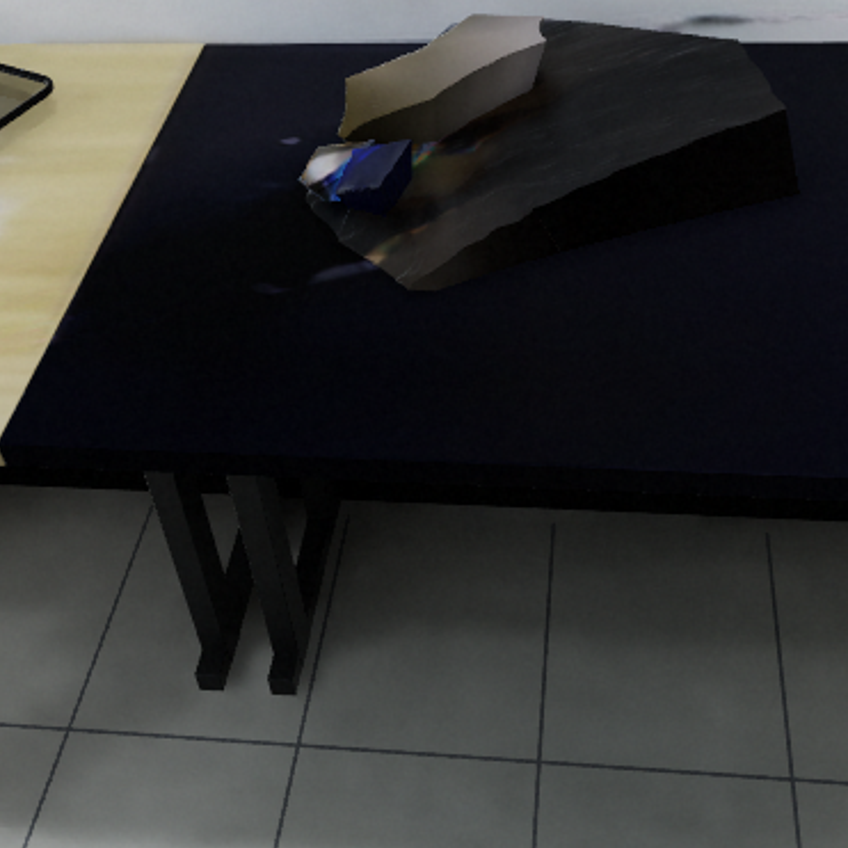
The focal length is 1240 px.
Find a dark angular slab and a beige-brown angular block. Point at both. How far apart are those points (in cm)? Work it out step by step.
Dark angular slab: pixel (702, 113), depth ≈ 103.5 cm
Beige-brown angular block: pixel (462, 81), depth ≈ 105.4 cm
Difference in the image plane ≈ 20.3 cm
Depth difference = 105.4 - 103.5 = 1.9 cm
Distance = √(difference in the image plane² + depth difference²) = √(20.3² + 1.9²) = 20.4 cm
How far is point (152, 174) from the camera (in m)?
1.169
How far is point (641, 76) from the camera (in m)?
1.074
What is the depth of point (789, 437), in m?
0.868
